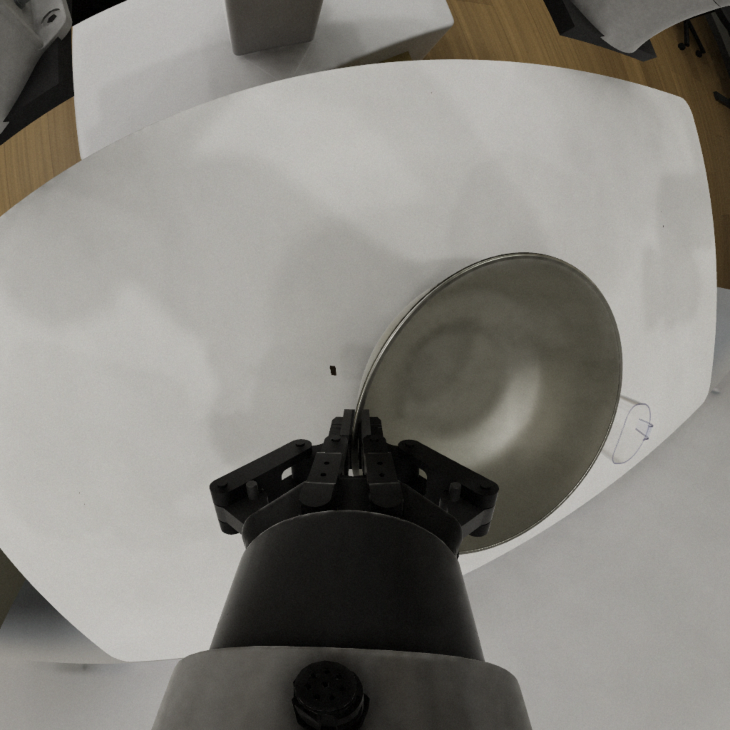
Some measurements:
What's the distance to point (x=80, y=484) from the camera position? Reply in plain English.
It's about 10.0 inches away.
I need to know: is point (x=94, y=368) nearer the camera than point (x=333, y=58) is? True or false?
true
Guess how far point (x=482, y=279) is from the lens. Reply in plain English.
About 9.6 inches from the camera.
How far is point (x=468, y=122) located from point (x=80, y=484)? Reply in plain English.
roughly 19.1 inches
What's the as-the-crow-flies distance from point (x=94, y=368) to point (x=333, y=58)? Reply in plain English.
I get 28.2 inches.
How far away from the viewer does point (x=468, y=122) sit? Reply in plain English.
About 9.9 inches.
